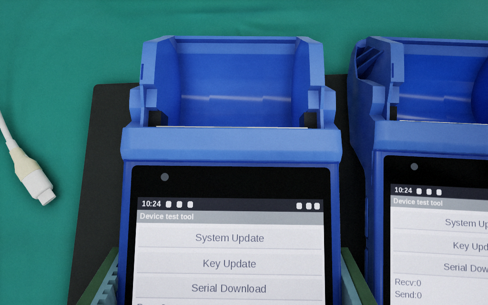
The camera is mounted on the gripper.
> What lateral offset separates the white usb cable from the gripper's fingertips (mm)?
117 mm left
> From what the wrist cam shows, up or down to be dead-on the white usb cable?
up
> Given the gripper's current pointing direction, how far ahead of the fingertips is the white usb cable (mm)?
~61 mm
